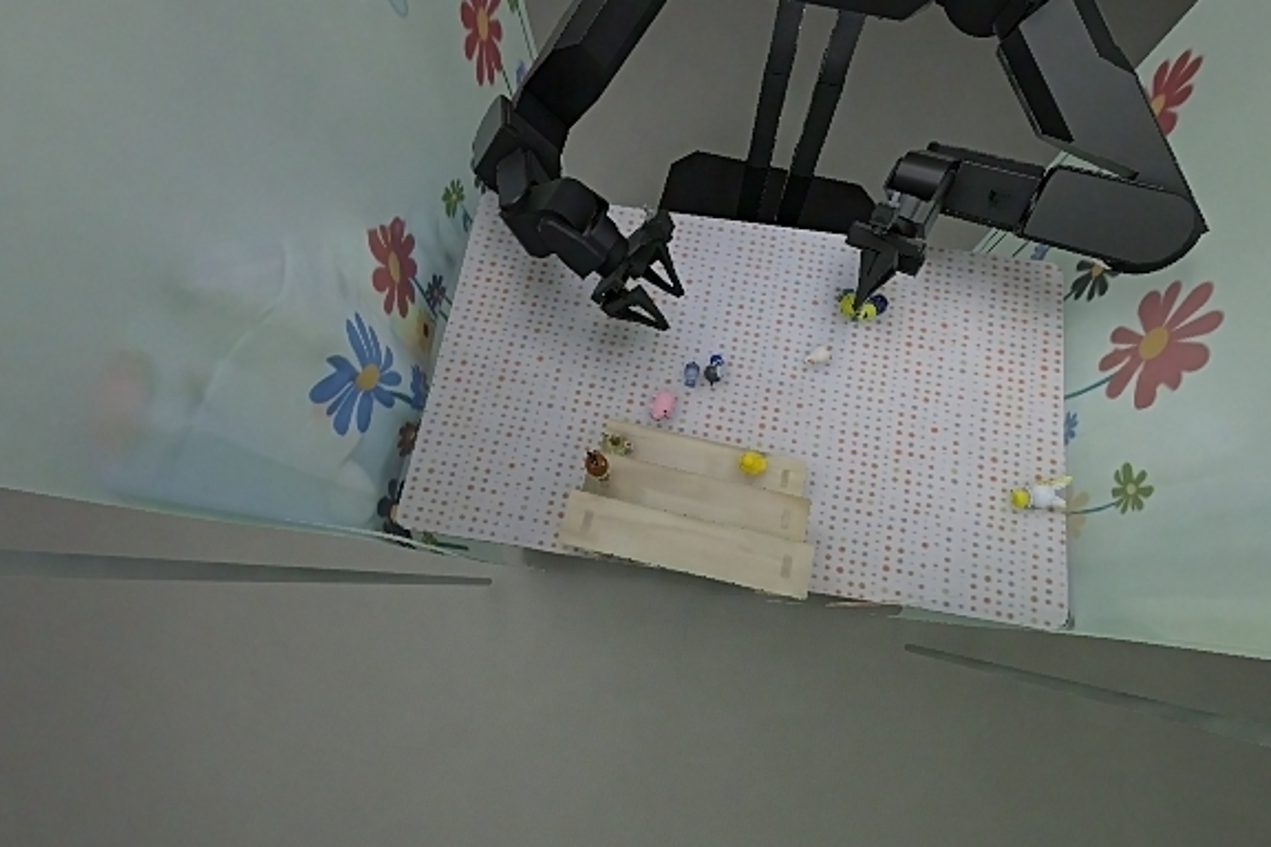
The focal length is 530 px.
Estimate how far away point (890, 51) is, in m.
1.907
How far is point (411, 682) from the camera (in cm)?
145.5
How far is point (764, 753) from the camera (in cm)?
141.0
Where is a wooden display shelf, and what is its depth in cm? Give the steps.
Pixel: (705, 497)
Edges: (583, 483), (805, 532)
Apparent span = √((805 − 583)² + (532 − 483)²) = 227 px
Physical span ≈ 29.9 cm
Distance = focal length × physical span / apparent span = 530 × 29.9 / 227 = 69.8 cm
